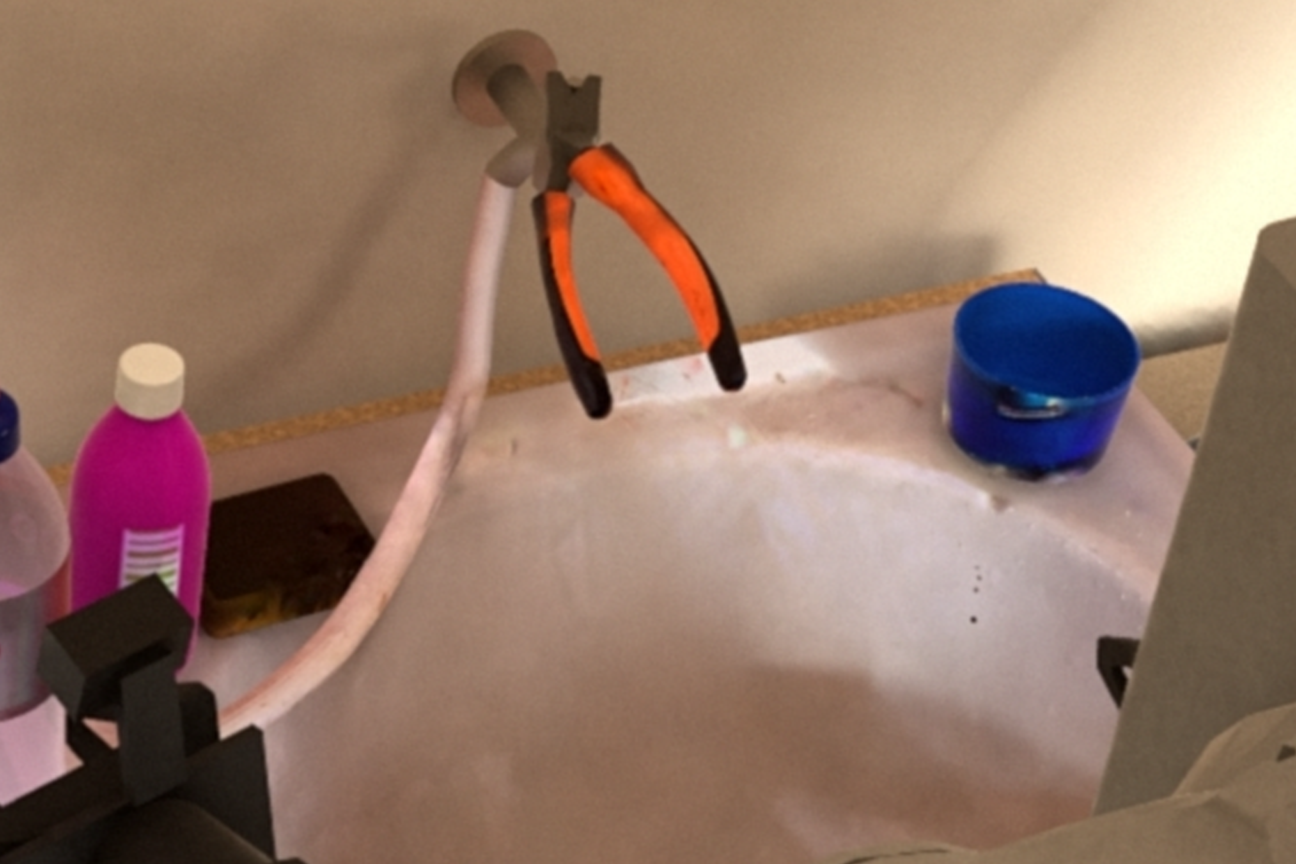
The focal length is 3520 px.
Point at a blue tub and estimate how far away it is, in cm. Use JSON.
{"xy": [1028, 404], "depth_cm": 176.8}
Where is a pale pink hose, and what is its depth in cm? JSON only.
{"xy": [365, 610], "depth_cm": 163.1}
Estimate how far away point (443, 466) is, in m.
1.687
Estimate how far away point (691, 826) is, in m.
1.846
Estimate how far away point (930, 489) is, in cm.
180.3
